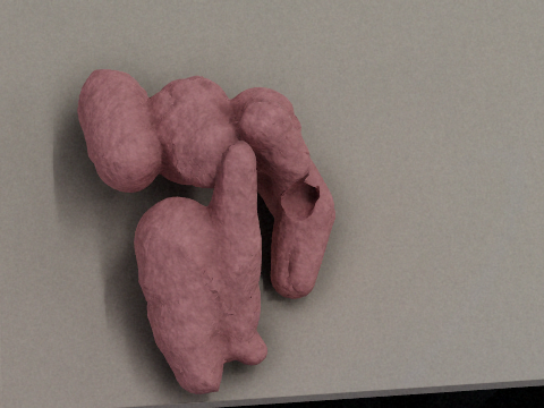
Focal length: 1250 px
Prompt: How far off is the spot at pixel (14, 323) from whoever took this picture?
Response: 54.4 cm

Prompt: From this vantage point, how far off is the spot at pixel (18, 308)?
Response: 54.6 cm

Prompt: How far from the spot at pixel (535, 134) is the spot at pixel (424, 193)?
Response: 6.0 cm

